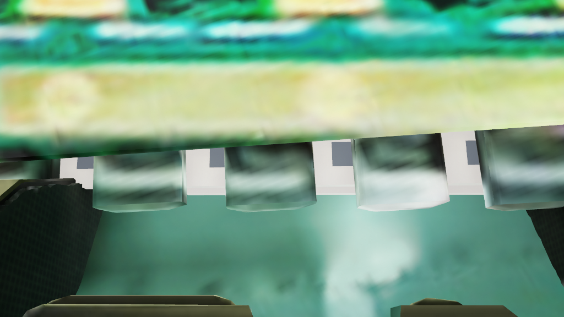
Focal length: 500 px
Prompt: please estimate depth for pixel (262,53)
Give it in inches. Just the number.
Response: 3.3

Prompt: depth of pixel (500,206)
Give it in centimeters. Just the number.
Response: 8.2

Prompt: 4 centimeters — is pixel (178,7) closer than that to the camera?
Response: No

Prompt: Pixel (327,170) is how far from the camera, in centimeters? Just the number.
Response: 9.0

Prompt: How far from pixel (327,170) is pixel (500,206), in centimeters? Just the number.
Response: 2.9

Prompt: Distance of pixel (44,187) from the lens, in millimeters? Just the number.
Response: 75

